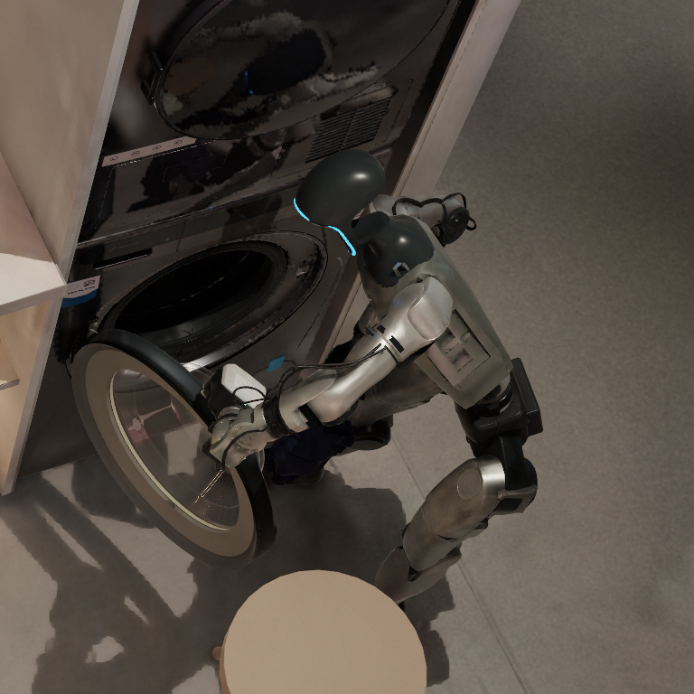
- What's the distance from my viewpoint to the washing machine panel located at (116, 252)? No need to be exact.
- About 14 feet.
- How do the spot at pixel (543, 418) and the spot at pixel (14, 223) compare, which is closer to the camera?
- That would be the spot at pixel (14, 223).
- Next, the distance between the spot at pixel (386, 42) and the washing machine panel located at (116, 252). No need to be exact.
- The distance is about 2 feet.
